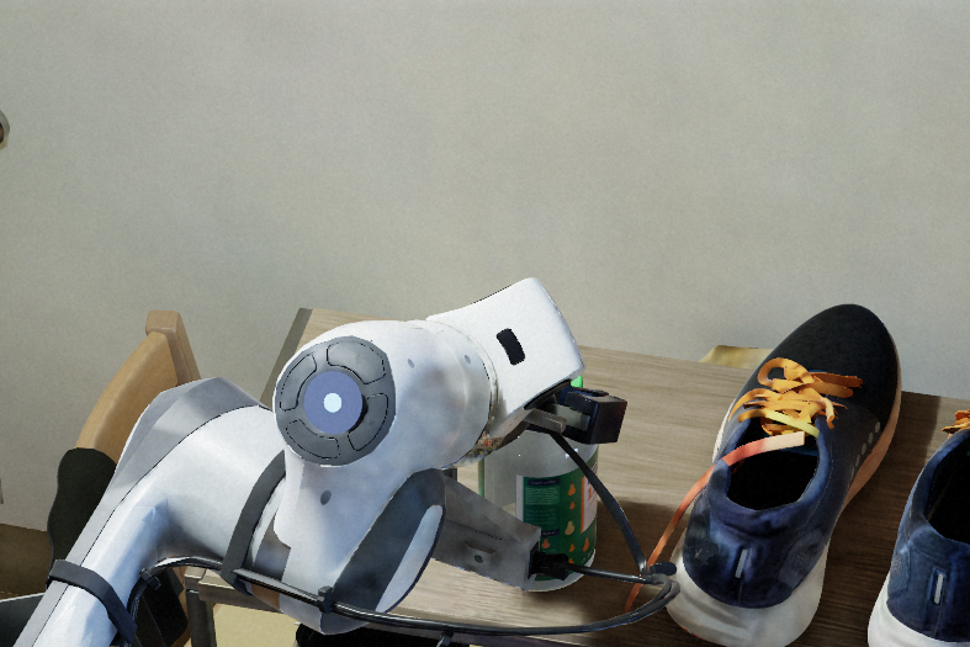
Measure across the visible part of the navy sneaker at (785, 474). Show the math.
Physical span: about 9.7 cm
Endpoints: (717, 438), (845, 506)
Span in the image = sqrt((845 - 717)^2 + (506 - 438)^2) = 145 px
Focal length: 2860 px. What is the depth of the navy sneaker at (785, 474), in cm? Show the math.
Distance from the camera = focal length * physical span / span in the image = 2860 * 9.7 / 145 = 191.3 cm
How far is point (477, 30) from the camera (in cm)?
273.1
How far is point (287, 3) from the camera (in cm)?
283.0
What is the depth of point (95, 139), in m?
3.096
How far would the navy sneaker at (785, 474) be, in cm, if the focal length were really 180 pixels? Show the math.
Distance from the camera = focal length * physical span / span in the image = 180 * 9.7 / 145 = 12.0 cm
